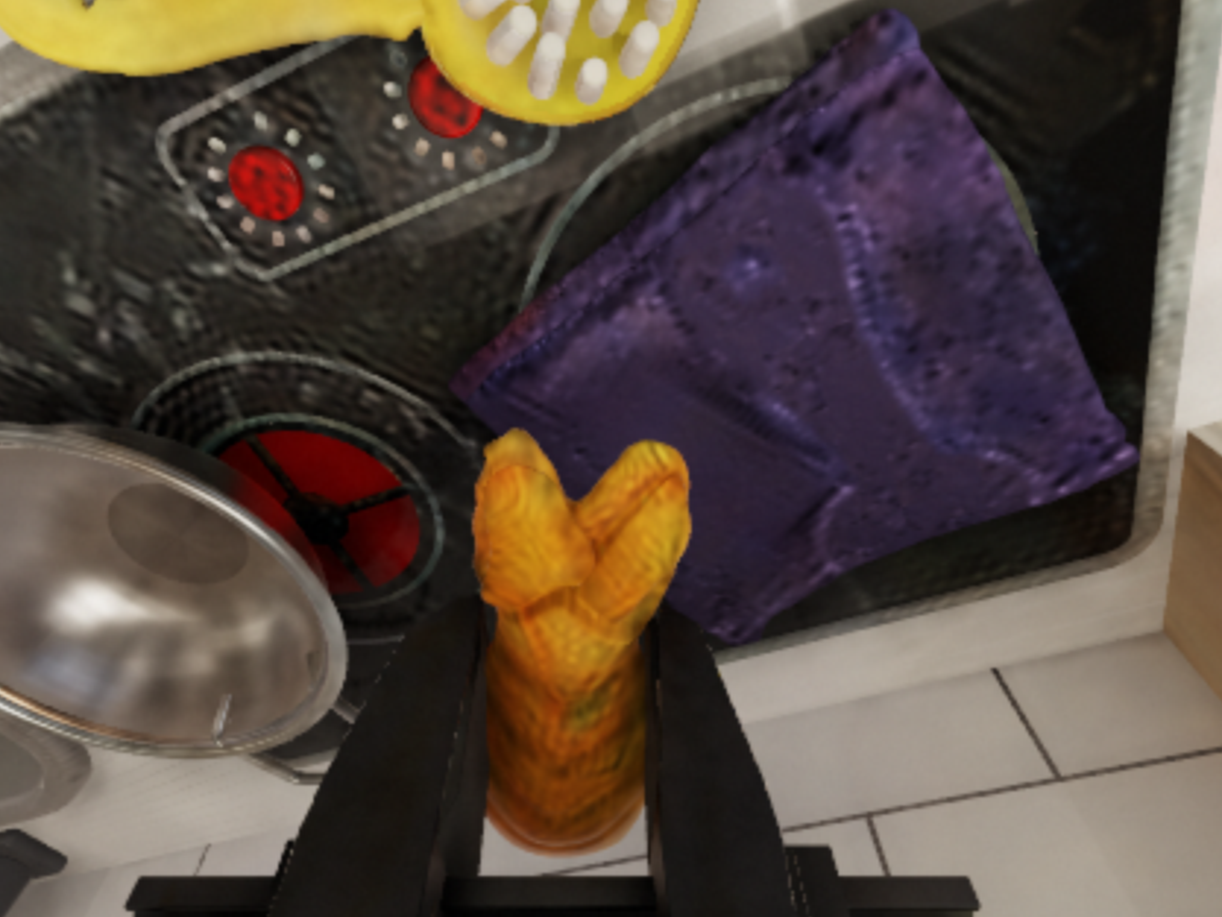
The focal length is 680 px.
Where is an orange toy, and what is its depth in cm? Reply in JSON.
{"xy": [546, 651], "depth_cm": 9.5}
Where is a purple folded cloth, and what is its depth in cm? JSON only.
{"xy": [804, 303], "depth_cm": 12.7}
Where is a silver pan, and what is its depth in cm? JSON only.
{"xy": [200, 610], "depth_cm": 18.3}
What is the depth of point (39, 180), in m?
0.123
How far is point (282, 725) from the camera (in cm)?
16.8
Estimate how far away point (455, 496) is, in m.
0.165
